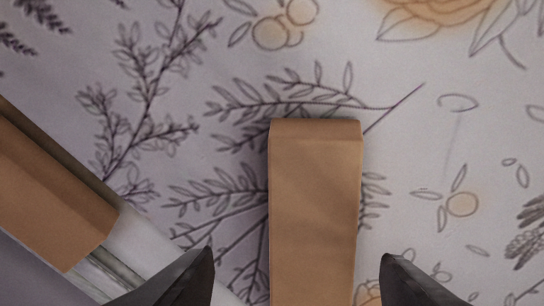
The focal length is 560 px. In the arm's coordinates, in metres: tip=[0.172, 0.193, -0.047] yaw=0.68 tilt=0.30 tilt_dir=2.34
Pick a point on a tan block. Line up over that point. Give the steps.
Tan block: at (314, 151)
Going straight down, the gripper lands at: (298, 213)
Gap right in the image ≈ 0.004 m
Gap up in the image ≈ 0.020 m
Image right, in the arm's axes = (cos(yaw), sin(yaw)) = (cos(0.68), sin(0.68)) = (0.778, 0.629)
Image up, in the arm's axes = (-sin(yaw), cos(yaw)) = (-0.629, 0.778)
Move = gap right * image right + gap up * image up = 0.004 * (0.778, 0.629) + 0.020 * (-0.629, 0.778) = (-0.009, 0.018) m
Target = tip + move = (0.172, 0.193) + (-0.009, 0.018) = (0.163, 0.211) m
Distance to move = sqrt((-0.009)^2 + 0.018^2) = 0.02012 m
Already lined up (within 0.02 m)? 0.02012 >= 0.02, so no
